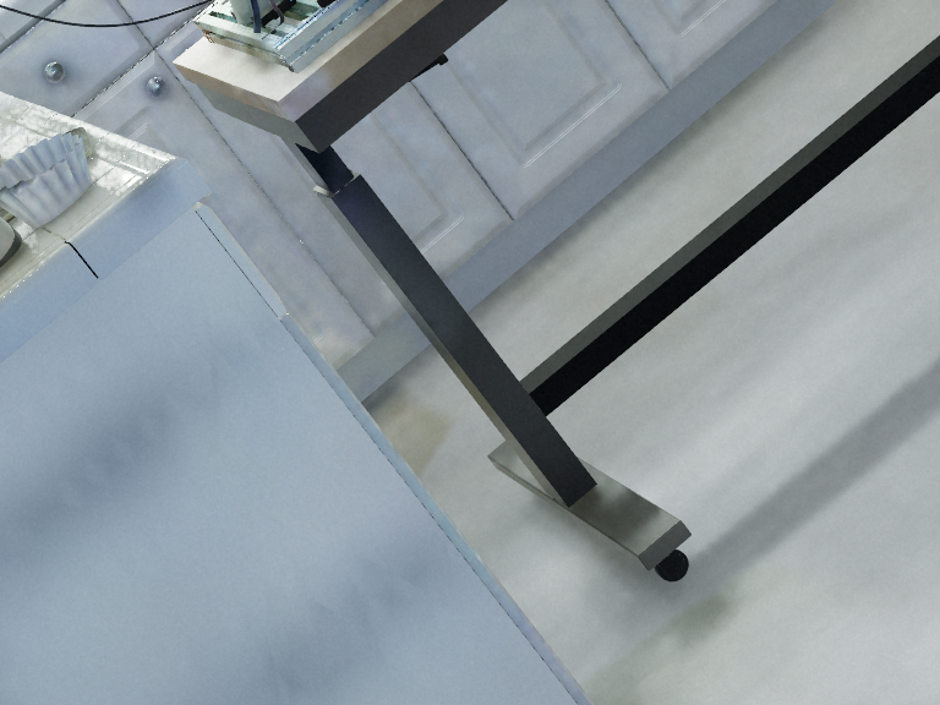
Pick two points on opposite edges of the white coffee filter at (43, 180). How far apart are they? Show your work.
Real size ≈ 11.1 cm
Opposite edges: (1, 207), (85, 154)
Apparent size = √((85 − 1)² + (207 − 154)²) = 99 px
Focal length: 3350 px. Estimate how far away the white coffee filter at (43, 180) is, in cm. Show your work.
Depth = focal length × real size ÷ apparent size = 3350 × 11.1 ÷ 99 = 375.6 cm
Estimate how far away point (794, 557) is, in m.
4.097
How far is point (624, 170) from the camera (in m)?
5.708
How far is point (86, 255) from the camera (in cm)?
358.1
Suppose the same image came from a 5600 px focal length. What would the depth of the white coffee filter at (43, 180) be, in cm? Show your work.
Depth = focal length × real size ÷ apparent size = 5600 × 11.1 ÷ 99 = 627.9 cm
